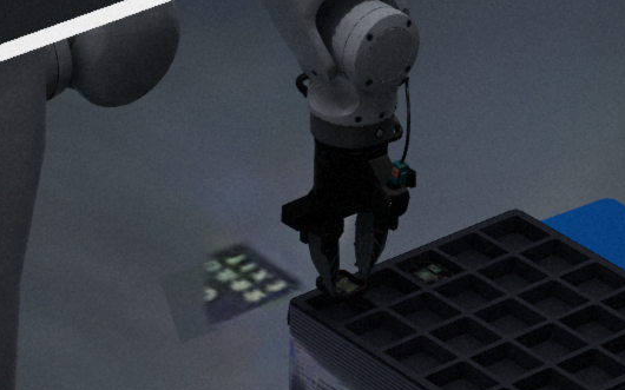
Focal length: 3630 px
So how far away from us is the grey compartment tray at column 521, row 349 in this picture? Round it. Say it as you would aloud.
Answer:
eleven feet
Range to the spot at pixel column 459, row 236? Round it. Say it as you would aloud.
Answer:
eleven feet
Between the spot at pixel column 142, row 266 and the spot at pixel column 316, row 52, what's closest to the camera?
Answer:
the spot at pixel column 316, row 52
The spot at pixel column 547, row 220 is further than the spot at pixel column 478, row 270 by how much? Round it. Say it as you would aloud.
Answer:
four feet
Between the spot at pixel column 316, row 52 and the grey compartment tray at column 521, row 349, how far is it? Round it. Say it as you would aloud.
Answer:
one foot
